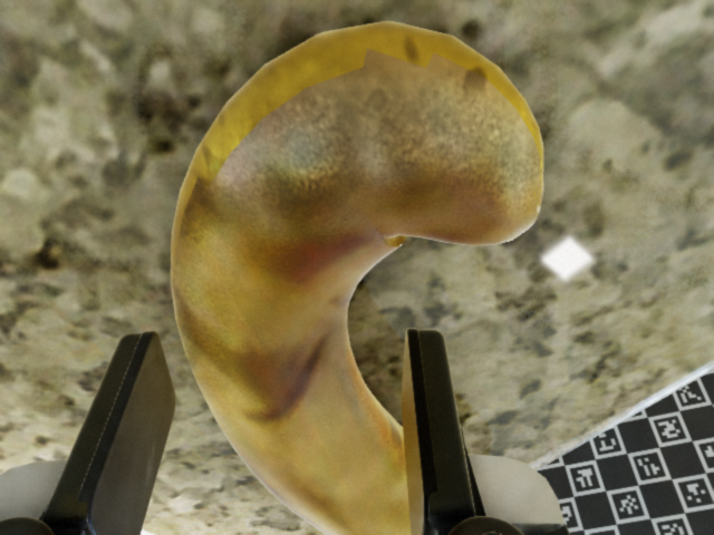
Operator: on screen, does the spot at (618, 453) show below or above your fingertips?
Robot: below
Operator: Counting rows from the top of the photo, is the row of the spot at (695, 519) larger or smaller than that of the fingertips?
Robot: larger
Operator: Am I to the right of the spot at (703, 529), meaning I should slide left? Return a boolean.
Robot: false
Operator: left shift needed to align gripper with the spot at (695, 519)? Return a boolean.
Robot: false
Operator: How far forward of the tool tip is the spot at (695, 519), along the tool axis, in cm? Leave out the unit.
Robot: 11.1
